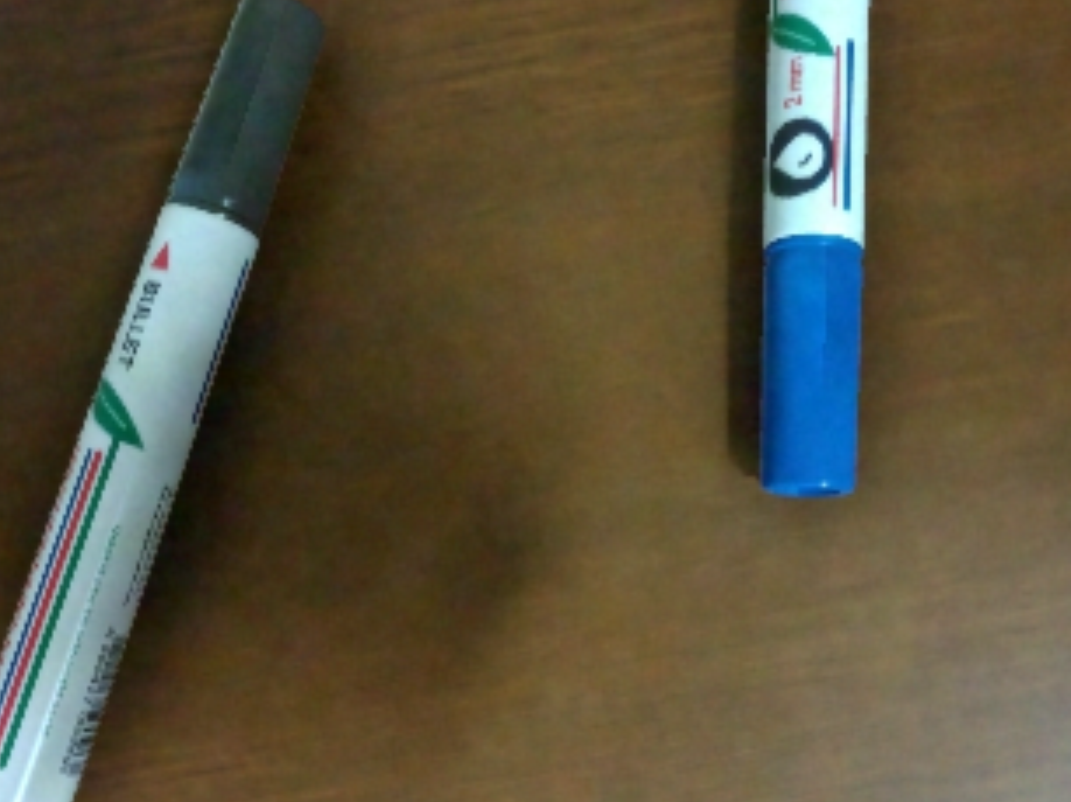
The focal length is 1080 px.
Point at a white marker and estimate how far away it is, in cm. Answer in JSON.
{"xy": [820, 106], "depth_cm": 16.5}
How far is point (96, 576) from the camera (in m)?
0.16
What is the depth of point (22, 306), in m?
0.18
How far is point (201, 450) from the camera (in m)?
0.18
